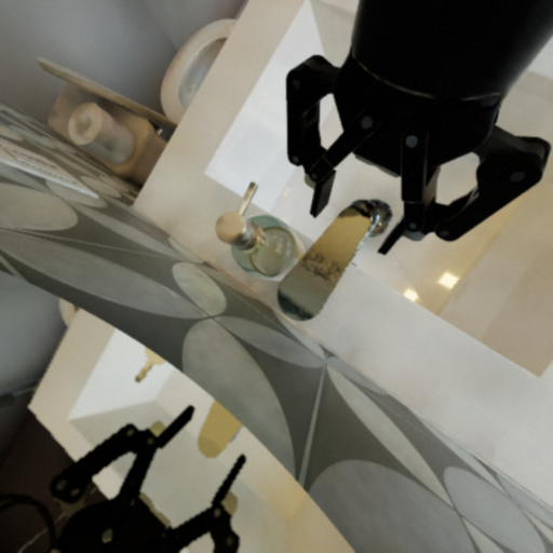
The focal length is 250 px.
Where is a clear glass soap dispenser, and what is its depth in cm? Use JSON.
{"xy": [278, 253], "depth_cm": 26.0}
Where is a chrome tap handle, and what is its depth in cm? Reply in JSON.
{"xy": [339, 244], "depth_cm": 21.7}
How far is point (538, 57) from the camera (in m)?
0.32
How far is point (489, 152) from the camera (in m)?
0.12
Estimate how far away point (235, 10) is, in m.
1.34
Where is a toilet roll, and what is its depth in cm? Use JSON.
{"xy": [105, 142], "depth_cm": 63.7}
